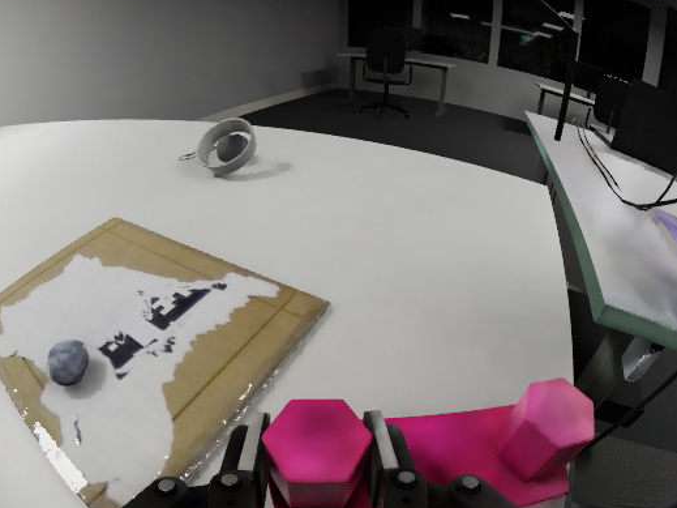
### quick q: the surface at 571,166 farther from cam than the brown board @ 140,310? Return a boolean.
true

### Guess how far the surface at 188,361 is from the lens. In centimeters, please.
20.4 centimeters

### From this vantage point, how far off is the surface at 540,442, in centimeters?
11.0 centimeters

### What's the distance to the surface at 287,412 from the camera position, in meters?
0.119 meters

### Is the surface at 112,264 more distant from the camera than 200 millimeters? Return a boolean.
true

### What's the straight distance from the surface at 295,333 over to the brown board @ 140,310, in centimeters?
12.4 centimeters

